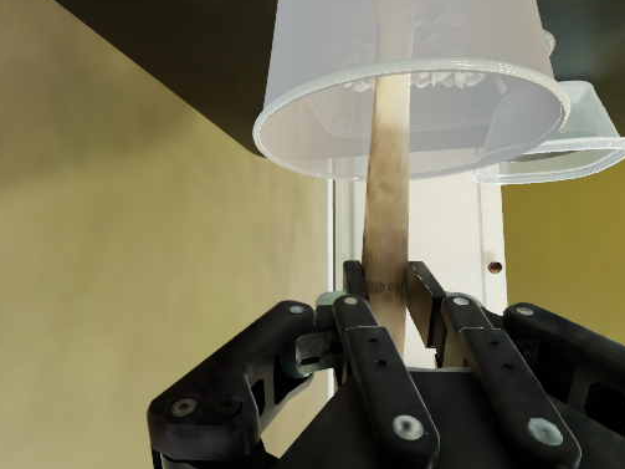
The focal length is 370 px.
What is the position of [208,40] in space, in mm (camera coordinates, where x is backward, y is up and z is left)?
(-352, 183, 99)

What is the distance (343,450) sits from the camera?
0.073 m

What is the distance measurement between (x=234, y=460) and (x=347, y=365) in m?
0.037

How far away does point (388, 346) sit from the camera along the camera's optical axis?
9.5 centimetres

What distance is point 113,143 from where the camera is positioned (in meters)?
0.368

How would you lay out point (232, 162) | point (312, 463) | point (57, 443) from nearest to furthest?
point (312, 463)
point (57, 443)
point (232, 162)

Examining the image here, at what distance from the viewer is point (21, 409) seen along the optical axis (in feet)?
0.901

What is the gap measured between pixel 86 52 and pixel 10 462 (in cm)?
33.4

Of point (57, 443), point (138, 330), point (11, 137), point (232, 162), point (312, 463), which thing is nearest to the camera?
point (312, 463)

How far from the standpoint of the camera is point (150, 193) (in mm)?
421

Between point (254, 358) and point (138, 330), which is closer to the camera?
point (254, 358)

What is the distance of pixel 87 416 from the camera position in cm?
33.1

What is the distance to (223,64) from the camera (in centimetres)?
39.2

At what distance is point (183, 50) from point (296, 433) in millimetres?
905

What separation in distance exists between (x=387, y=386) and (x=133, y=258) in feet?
1.219

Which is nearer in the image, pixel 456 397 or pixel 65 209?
pixel 456 397

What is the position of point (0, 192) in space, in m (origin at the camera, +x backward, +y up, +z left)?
(-0.263, 0.030, 0.220)

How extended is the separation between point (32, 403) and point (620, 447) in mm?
354

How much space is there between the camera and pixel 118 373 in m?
0.368

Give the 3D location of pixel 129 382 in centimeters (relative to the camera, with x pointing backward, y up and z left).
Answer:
(-38.3, -15.1, 18.7)

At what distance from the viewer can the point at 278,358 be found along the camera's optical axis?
129 millimetres

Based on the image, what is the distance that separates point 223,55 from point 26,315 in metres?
0.288

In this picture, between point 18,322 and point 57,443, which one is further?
point 57,443
